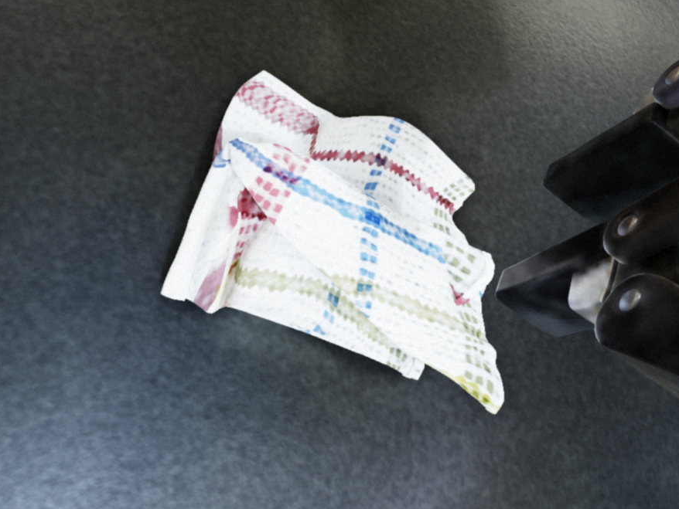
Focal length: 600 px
Operator: For this image, is the white checkered cloth @ [284, 162] less than 50 cm away from the camera? Write 1 for yes and 0 for no.
Robot: 1
Operator: Given 40 cm, is the point at [357, 93] nearer the camera than that? Write 1 for yes and 0 for no.
Robot: 1
Operator: how much behind the point at [659, 285] is the point at [455, 335]
Reply in plain English.
Robot: The depth of the point at [455, 335] exceeds that of the point at [659, 285] by 14.8 cm.
Operator: Check whether the distance from the camera to the point at [455, 256] is below 20 cm. Write 1 for yes and 0 for no.
Robot: 0
